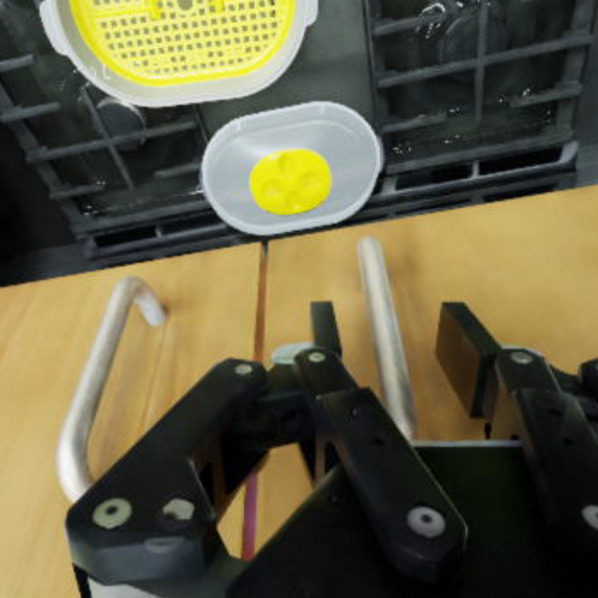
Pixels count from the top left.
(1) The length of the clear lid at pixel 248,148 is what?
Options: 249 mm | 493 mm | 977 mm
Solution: 249 mm
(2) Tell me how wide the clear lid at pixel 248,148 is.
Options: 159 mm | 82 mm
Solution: 159 mm
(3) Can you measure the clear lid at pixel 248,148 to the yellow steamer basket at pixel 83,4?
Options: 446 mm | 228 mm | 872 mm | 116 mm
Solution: 228 mm
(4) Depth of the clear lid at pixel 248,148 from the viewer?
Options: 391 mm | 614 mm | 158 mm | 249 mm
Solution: 614 mm
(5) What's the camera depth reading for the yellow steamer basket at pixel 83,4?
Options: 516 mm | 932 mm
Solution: 516 mm
